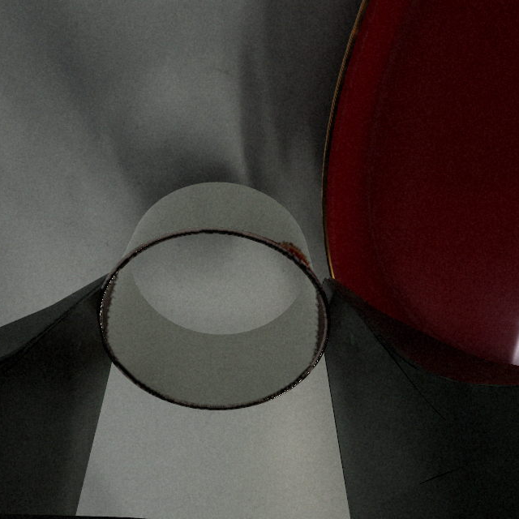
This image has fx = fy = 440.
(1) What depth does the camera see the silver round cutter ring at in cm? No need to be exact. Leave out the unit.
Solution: 15
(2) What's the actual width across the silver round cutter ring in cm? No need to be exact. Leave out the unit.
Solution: 7
